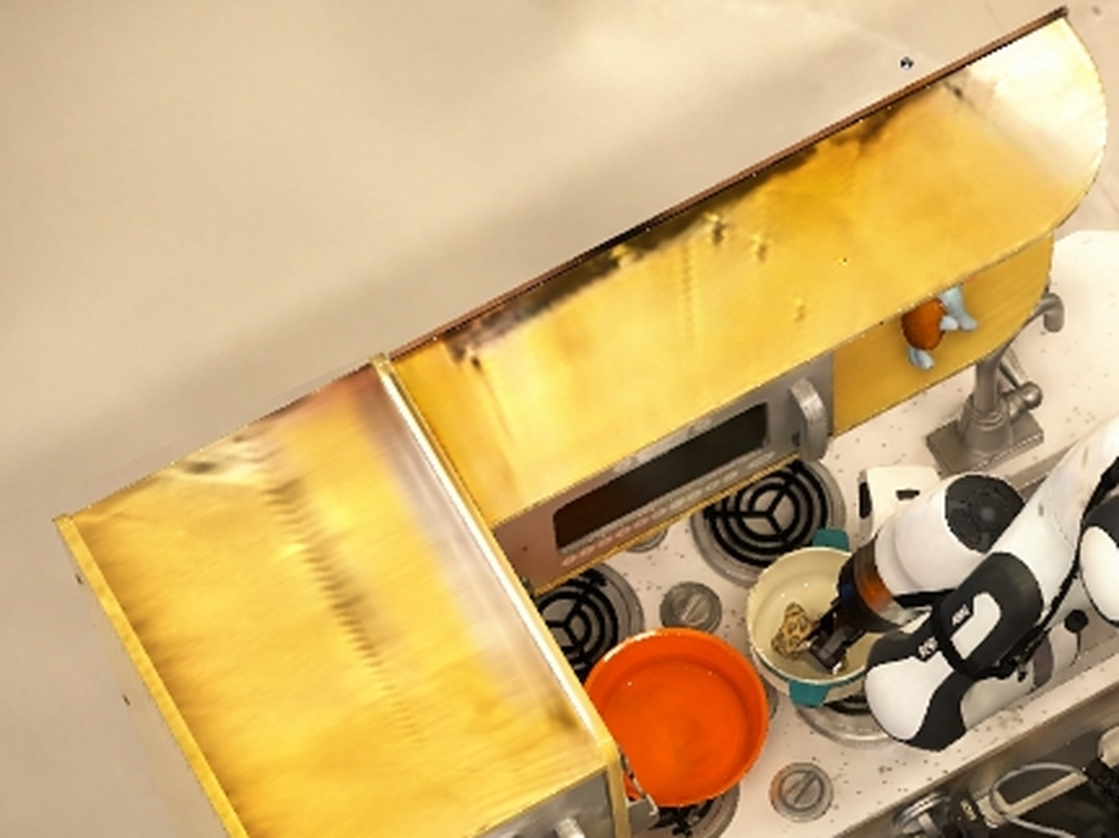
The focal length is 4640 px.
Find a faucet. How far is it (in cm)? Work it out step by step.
Location: (964, 450)
Edges: (934, 459), (1017, 411)
Apparent size = √((1017 − 934)² + (459 − 411)²) = 96 px
Real size ≈ 8.5 cm
Distance from the camera = focal length × real size / apparent size = 4640 × 8.5 / 96 = 410.8 cm
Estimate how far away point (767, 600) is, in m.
3.960
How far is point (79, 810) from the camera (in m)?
4.528
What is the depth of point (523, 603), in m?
3.497
